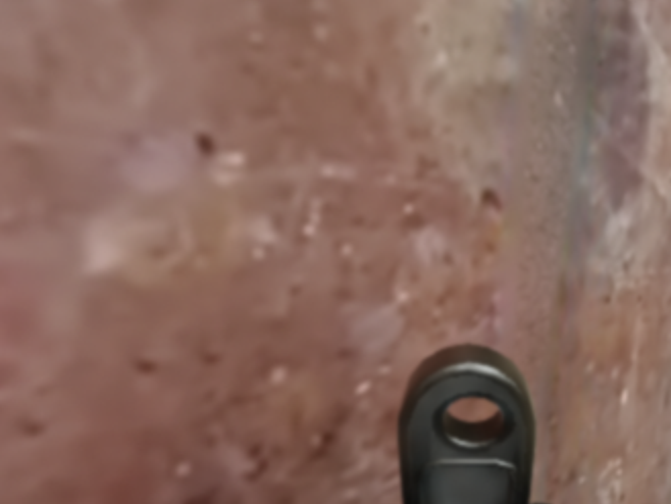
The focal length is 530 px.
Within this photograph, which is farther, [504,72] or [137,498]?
[504,72]

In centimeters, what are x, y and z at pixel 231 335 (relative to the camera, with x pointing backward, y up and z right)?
(-18.3, -2.8, -3.1)

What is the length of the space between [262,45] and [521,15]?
11.0 centimetres

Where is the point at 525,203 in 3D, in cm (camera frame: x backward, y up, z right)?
(-22.6, 2.2, 8.6)

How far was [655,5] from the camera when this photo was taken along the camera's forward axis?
0.25 metres

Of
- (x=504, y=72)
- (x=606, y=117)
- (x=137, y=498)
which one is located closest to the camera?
(x=137, y=498)

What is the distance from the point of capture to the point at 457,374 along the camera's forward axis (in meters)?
0.08

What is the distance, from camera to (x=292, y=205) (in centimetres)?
18.6

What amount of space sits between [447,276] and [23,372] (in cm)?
14.0

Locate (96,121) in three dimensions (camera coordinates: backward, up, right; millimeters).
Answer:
(-163, 34, -61)

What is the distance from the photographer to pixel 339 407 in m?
0.20

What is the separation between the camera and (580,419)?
25.9 centimetres

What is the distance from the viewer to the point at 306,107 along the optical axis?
0.604ft

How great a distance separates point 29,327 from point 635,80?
0.877 feet

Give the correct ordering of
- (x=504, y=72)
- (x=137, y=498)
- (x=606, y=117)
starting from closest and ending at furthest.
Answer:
(x=137, y=498)
(x=504, y=72)
(x=606, y=117)

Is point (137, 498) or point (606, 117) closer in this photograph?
point (137, 498)

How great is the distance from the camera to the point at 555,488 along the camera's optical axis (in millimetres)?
257

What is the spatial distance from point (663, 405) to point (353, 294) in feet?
0.76

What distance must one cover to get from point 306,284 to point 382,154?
0.05m

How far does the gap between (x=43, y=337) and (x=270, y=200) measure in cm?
7.2

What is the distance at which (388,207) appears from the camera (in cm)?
20.0

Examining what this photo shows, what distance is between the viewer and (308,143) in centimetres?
18.6
